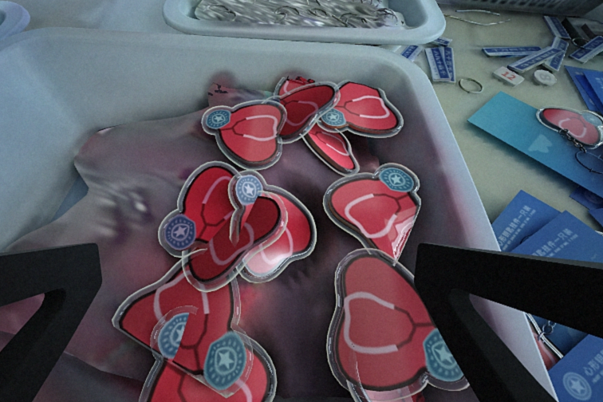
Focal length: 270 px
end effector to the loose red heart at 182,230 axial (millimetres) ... 49
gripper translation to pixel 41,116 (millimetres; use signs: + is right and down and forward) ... -178, -46, +144
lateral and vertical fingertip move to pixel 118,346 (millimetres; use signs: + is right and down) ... -63, +55
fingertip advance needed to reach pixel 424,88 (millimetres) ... 110
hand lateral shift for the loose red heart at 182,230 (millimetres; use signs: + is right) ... -39
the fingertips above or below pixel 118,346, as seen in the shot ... above
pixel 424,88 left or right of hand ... right
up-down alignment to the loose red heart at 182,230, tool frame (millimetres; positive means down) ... +11
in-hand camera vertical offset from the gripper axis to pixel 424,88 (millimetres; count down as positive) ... -64
